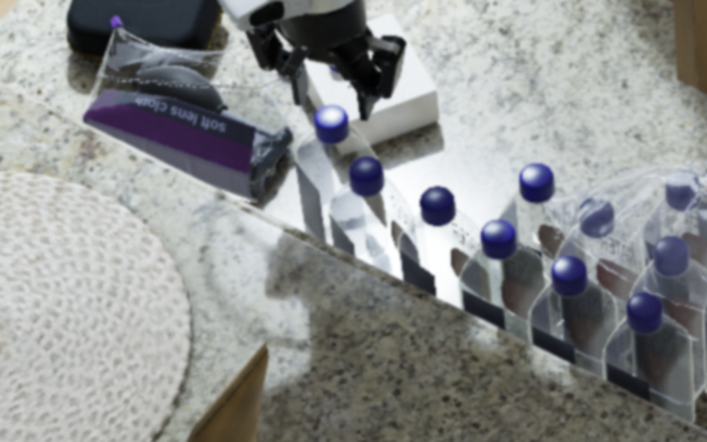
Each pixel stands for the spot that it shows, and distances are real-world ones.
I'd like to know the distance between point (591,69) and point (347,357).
Approximately 0.47 m
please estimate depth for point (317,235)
Approximately 4.33 m
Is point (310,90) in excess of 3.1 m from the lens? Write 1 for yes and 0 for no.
1
